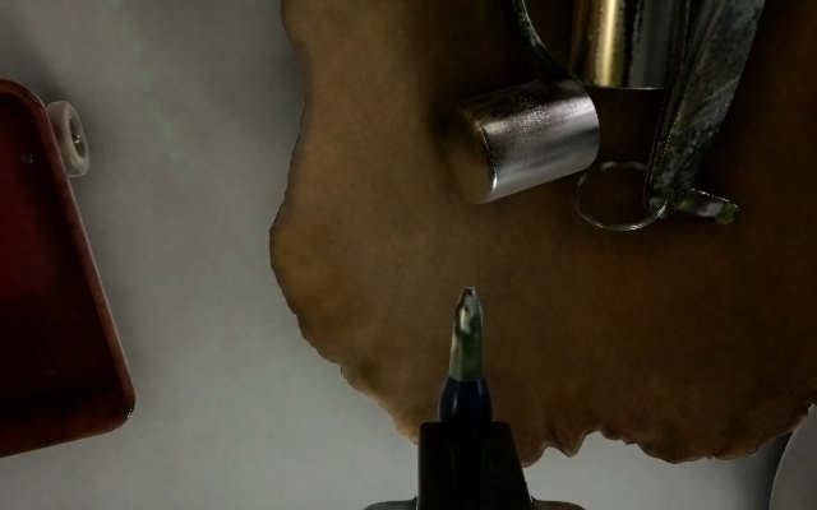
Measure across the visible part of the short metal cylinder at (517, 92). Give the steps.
Real size ≈ 4.0 cm
Opposite edges: (441, 119), (569, 75)
Size in the image = √((569 - 441)² + (119 - 75)²) = 135 px
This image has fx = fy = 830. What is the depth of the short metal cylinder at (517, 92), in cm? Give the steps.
Depth = focal length × real size / size in the image = 830 × 4.0 / 135 = 24.6 cm
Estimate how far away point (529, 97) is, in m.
0.235
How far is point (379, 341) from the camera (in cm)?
24.2
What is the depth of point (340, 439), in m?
0.298
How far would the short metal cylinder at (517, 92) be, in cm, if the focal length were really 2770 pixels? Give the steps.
Depth = focal length × real size / size in the image = 2770 × 4.0 / 135 = 82.1 cm
